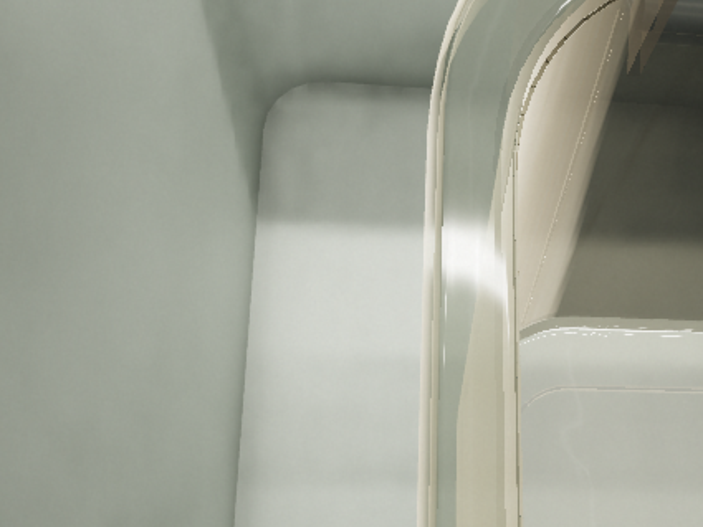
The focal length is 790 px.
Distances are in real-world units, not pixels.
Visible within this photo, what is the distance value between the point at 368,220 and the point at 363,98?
42 mm

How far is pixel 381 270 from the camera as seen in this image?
9.21 inches

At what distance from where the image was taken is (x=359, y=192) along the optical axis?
0.24 m

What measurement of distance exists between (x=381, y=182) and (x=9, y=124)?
145 mm

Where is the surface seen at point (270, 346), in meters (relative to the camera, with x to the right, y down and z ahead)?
(-0.022, 0.024, 0.225)

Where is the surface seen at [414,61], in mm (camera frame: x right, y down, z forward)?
(20, -60, 249)

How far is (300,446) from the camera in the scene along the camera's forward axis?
213mm

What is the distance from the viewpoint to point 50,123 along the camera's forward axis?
0.12 meters

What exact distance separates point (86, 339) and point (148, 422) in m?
0.03

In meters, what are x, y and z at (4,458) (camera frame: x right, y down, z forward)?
(-0.043, 0.025, 0.104)

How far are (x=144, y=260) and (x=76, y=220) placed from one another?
27 mm

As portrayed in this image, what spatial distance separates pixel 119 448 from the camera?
13.8 centimetres

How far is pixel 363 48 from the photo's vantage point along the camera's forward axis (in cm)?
24.6

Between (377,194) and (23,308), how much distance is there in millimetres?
145

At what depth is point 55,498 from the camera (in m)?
0.12

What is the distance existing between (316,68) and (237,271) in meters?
0.07

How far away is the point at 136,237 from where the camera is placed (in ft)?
0.49

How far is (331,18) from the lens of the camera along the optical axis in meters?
0.24
